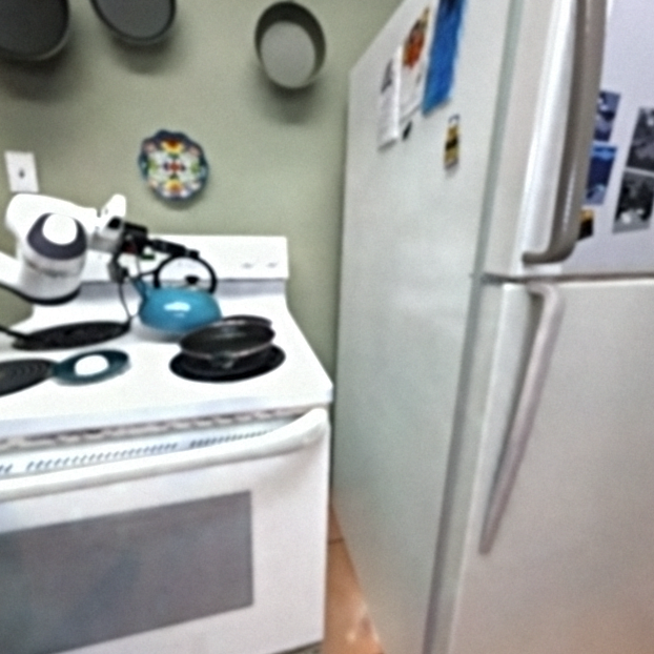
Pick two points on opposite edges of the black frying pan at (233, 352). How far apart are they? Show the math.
Physical size ≈ 19.5 cm
Edges: (177, 344), (272, 344)
Size in the image = 272 − 177 = 95 px
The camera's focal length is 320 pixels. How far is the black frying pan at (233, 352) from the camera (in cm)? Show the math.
Depth = focal length × physical size / size in the image = 320 × 19.5 / 95 = 65.7 cm
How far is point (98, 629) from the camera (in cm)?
57.9
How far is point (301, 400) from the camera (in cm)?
57.1
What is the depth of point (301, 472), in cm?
61.1
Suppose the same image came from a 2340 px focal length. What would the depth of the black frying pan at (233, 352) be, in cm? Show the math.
Depth = focal length × physical size / size in the image = 2340 × 19.5 / 95 = 480.3 cm
